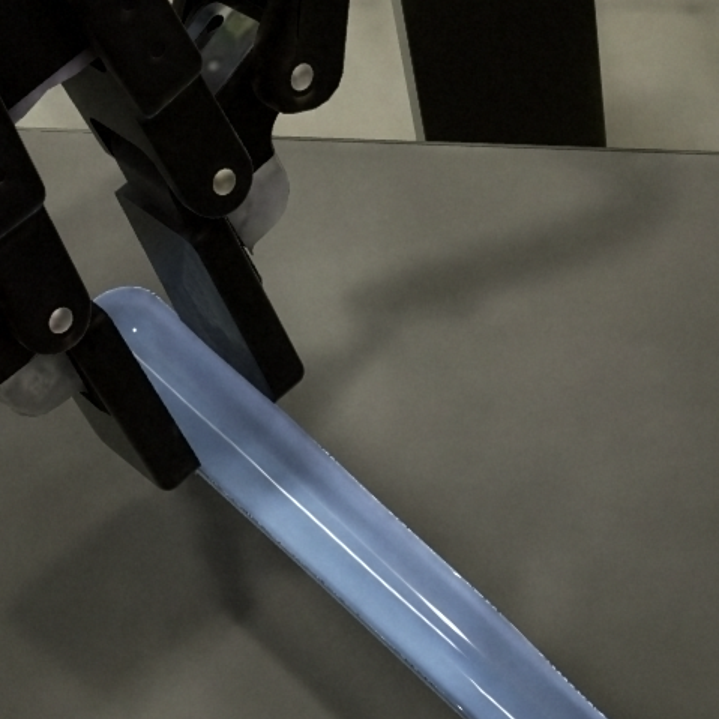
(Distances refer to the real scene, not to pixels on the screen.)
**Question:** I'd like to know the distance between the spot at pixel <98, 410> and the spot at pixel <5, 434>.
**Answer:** The spot at pixel <5, 434> lies at a distance from the spot at pixel <98, 410> of about 0.048 m.

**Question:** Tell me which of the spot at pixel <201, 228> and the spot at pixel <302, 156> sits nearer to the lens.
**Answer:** For the spot at pixel <201, 228> versus the spot at pixel <302, 156>, closer to the camera is the spot at pixel <201, 228>.

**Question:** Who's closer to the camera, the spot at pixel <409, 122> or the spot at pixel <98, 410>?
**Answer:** In the comparison between the spot at pixel <409, 122> and the spot at pixel <98, 410>, the closer to the camera is the spot at pixel <98, 410>.

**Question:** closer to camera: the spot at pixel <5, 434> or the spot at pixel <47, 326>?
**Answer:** Checking the spot at pixel <5, 434> against the spot at pixel <47, 326>, the one with less depth is the spot at pixel <47, 326>.

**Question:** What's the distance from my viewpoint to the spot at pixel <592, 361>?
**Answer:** Relative to the camera, the spot at pixel <592, 361> sits at a depth of 0.519 m.

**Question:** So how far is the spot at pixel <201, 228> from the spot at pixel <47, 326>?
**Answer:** The distance separating the spot at pixel <201, 228> and the spot at pixel <47, 326> is roughly 0.030 m.

